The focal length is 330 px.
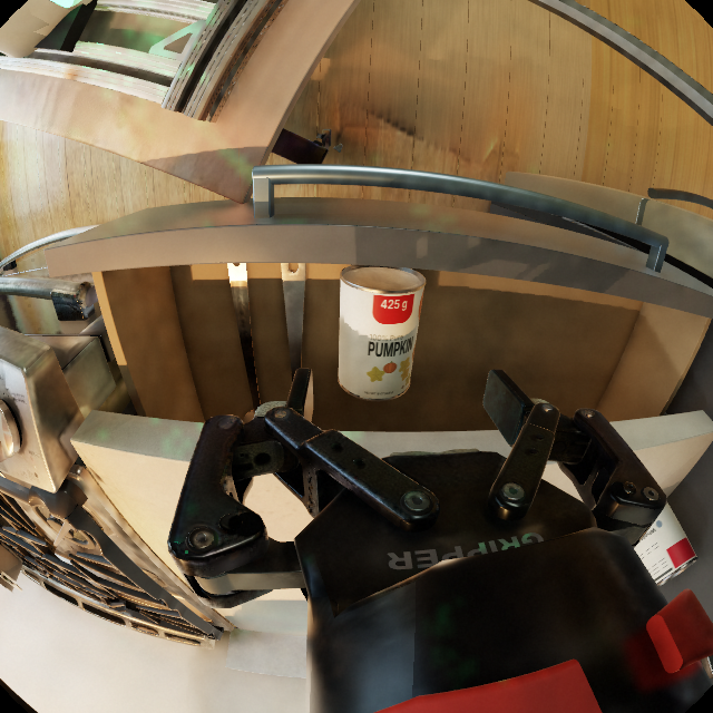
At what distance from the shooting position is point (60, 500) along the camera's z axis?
18.4 cm

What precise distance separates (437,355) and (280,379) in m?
0.19

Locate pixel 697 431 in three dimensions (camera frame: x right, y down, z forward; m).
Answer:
(0.377, 0.083, 0.223)

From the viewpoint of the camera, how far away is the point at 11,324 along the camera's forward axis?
0.27 meters

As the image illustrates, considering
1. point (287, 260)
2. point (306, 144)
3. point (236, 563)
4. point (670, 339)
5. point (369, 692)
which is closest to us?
point (369, 692)

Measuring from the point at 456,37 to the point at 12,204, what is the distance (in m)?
1.80

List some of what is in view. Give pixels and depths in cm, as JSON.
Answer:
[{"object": "pumpkin can", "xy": [388, 348], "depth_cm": 28.4}, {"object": "steel utensil", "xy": [242, 299], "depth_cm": 33.1}, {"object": "metal utensil", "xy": [292, 310], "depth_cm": 33.6}]

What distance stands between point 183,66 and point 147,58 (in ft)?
0.12

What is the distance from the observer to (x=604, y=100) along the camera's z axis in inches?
26.73

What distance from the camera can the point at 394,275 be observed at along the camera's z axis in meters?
0.30

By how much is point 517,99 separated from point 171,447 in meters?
1.18

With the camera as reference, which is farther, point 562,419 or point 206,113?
point 206,113

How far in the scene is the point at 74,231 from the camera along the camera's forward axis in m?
0.50

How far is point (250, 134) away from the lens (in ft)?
0.73

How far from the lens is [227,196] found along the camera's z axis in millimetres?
252

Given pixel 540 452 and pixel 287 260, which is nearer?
pixel 540 452

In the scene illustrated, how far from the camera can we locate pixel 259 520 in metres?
0.07

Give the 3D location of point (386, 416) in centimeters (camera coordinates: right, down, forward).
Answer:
(3.8, 7.7, 42.6)
